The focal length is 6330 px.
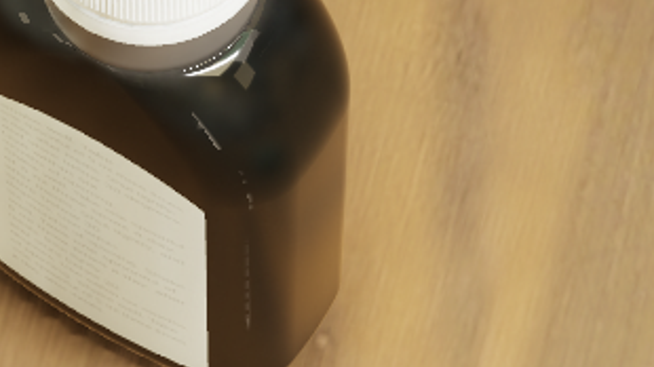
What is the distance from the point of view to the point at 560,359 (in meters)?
0.87

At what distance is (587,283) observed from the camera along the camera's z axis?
2.874 feet

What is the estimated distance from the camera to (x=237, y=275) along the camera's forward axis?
0.83m

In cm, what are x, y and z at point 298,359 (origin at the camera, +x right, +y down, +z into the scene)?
(-0.4, 2.4, 87.0)

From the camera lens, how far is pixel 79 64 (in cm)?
79.8

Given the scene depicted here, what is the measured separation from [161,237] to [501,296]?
67 millimetres

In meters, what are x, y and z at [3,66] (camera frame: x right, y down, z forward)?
(-0.041, -0.015, 0.810)

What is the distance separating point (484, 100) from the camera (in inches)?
34.97

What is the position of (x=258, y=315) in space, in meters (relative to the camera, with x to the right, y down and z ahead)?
(-0.009, 0.018, 0.842)

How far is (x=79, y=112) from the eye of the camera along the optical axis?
807 millimetres

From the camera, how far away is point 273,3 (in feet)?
2.63

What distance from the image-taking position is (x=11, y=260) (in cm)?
86.3

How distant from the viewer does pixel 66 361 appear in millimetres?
870
